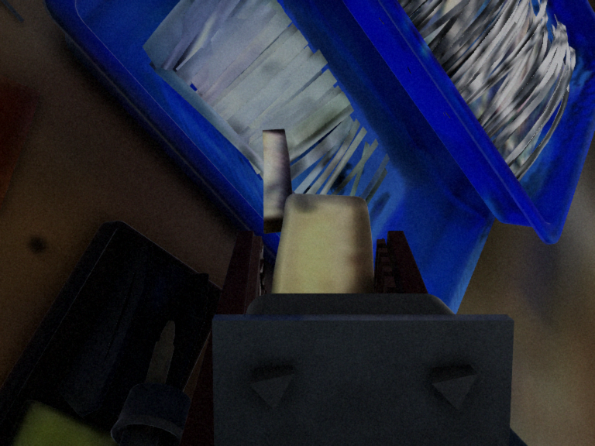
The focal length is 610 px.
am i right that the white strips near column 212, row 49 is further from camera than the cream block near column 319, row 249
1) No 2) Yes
2
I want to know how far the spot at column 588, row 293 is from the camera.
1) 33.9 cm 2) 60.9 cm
2
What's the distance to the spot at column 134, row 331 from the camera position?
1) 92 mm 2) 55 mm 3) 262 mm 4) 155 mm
3
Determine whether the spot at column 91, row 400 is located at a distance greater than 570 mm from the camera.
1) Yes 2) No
2
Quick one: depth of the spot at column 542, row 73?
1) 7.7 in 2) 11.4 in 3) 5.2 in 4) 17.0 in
4
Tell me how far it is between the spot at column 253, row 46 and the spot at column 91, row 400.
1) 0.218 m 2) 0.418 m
1
